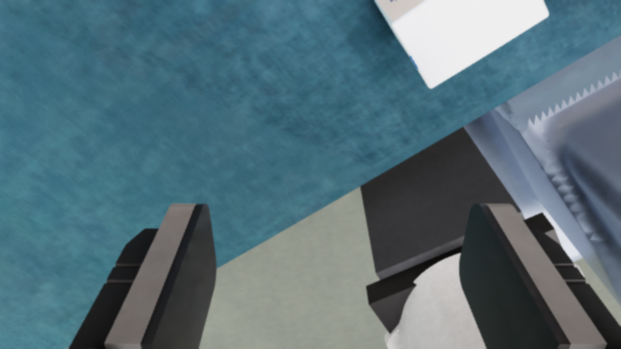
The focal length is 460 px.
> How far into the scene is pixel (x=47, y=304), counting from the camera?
Roughly 0.453 metres.
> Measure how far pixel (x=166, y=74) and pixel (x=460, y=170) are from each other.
Just about 0.312 metres.
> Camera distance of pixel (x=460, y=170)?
Pixel (x=460, y=170) sits about 0.491 metres away.
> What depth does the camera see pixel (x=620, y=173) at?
Estimated at 0.423 metres.
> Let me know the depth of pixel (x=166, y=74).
Pixel (x=166, y=74) sits about 0.337 metres away.
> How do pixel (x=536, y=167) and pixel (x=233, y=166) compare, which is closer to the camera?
Pixel (x=233, y=166), by the look of it.
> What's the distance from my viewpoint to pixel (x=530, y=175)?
It's about 0.673 metres away.
